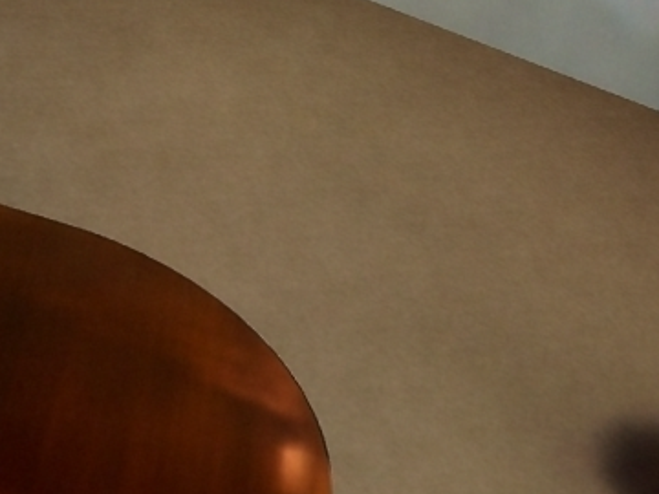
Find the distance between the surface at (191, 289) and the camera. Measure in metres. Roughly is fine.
about 0.8 m

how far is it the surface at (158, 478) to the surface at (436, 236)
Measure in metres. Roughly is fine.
about 1.7 m

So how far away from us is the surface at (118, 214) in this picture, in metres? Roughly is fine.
about 2.2 m

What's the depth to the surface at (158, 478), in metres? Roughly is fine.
about 0.7 m

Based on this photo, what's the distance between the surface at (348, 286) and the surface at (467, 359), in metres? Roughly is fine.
about 0.2 m

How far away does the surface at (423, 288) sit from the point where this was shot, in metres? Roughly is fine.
about 2.3 m

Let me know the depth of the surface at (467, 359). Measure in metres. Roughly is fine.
about 2.2 m

